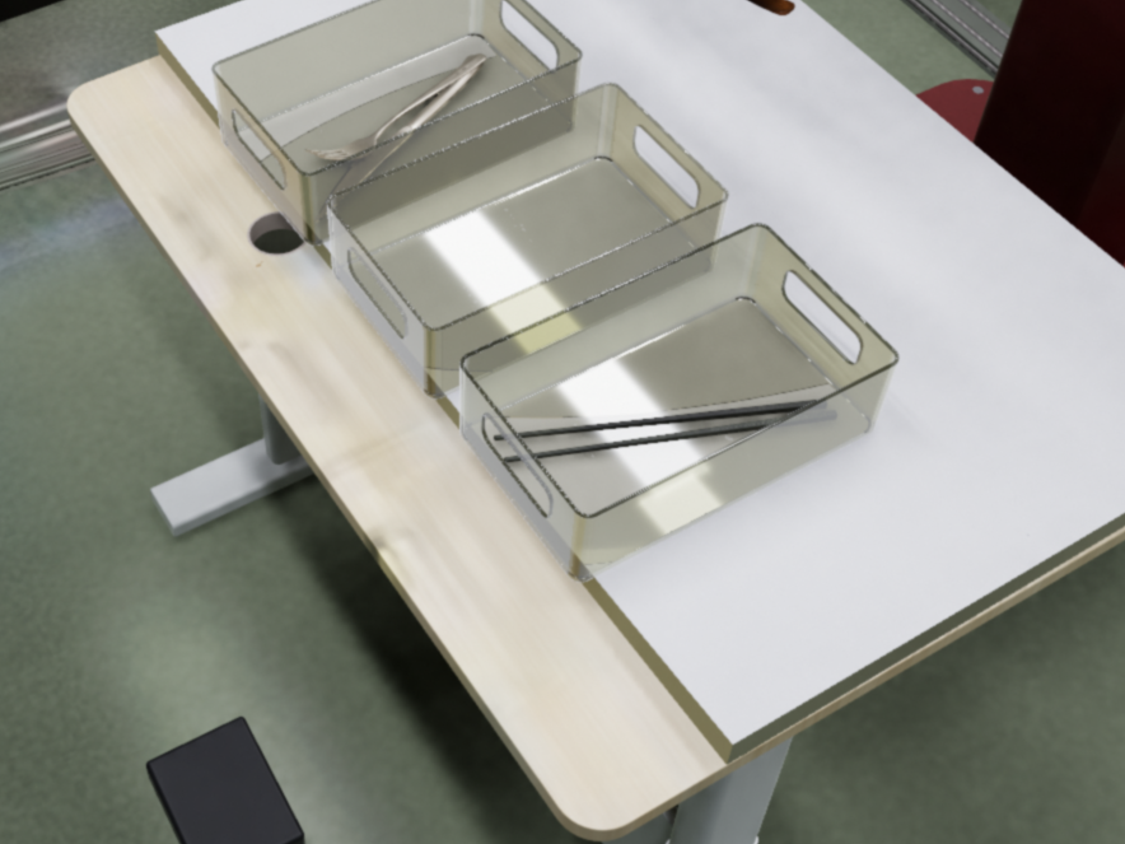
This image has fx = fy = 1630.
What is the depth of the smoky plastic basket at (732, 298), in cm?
113.8
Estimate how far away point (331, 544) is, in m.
1.837
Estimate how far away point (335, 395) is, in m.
1.191
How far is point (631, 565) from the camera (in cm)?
106.8
